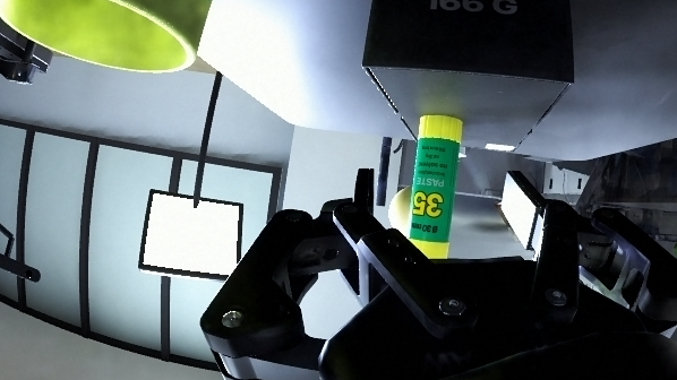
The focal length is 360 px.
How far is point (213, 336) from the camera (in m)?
0.067
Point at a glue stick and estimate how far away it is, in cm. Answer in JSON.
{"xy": [438, 197], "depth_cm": 23.2}
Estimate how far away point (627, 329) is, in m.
0.066
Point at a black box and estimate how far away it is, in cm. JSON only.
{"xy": [496, 26], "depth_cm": 15.5}
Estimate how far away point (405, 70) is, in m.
0.165
